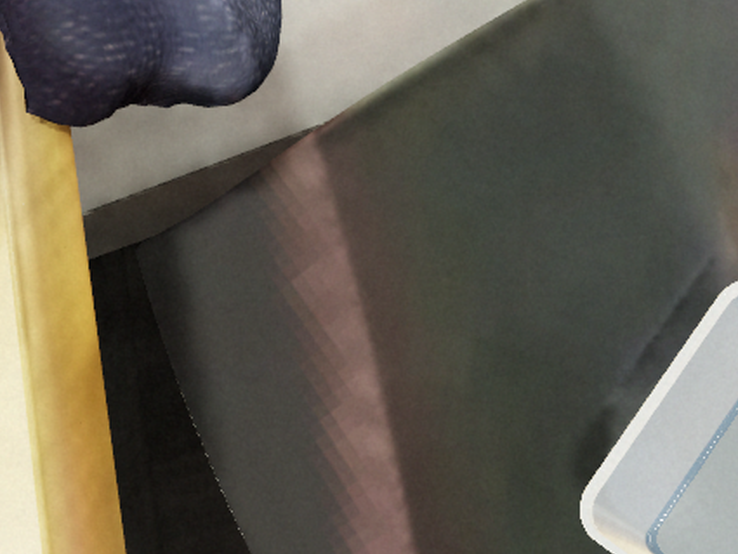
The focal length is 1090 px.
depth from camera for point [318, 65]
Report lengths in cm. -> 96.2
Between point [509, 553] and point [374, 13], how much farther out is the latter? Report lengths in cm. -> 37.5
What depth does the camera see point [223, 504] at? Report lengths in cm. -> 112.6
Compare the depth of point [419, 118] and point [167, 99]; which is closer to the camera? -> point [167, 99]
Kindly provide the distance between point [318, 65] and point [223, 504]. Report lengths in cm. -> 45.5
